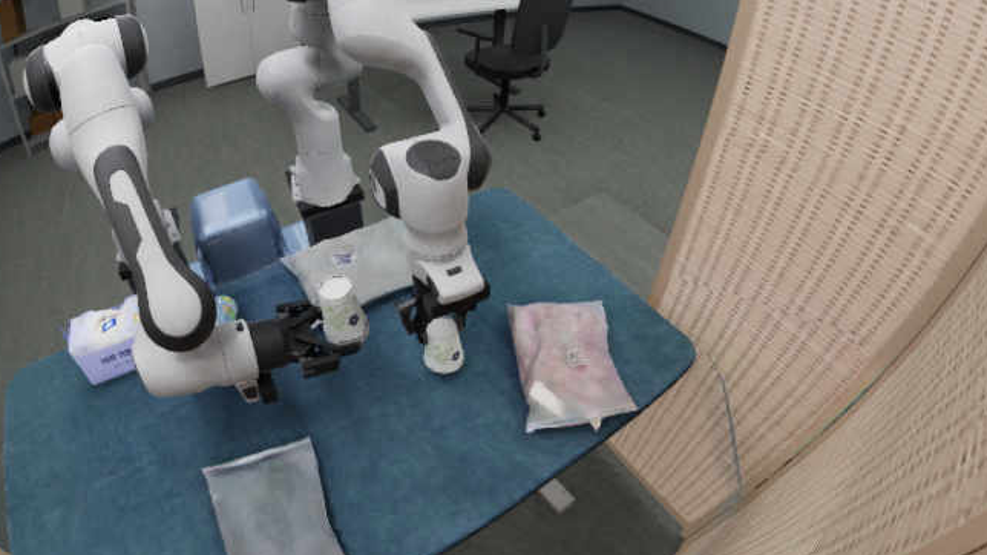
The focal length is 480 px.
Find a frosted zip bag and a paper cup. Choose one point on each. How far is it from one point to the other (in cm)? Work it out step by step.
Frosted zip bag: at (554, 393), depth: about 74.6 cm
Paper cup: at (347, 322), depth: about 64.8 cm
Difference across the image: about 33.2 cm
Depth difference = 74.6 - 64.8 = 9.8 cm
Straight-line distance = sqrt(difference across the image^2 + depth difference^2) = sqrt(33.2^2 + 9.8^2) = 34.6 cm
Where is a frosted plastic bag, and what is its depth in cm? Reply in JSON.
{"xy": [296, 548], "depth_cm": 46.5}
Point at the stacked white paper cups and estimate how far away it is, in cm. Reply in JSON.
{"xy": [440, 338], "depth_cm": 74.7}
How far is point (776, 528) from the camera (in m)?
0.574
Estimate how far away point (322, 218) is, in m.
1.103
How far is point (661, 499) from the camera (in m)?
1.244
